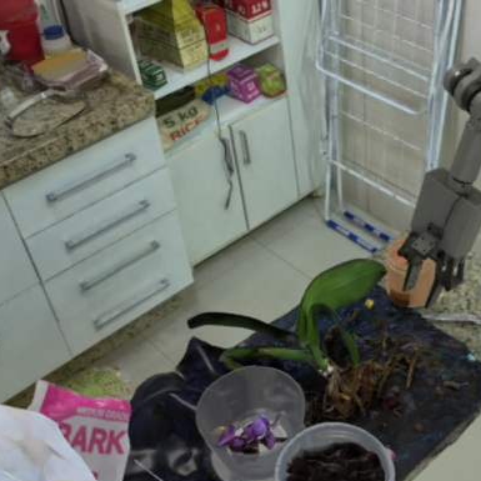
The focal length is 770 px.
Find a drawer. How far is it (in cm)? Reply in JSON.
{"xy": [71, 233], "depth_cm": 222.6}
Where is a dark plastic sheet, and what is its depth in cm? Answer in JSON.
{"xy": [426, 442], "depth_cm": 110.0}
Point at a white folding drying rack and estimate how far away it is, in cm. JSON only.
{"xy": [436, 66], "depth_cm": 235.6}
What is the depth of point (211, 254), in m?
2.93
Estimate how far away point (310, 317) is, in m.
1.18
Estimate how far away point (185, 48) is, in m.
2.48
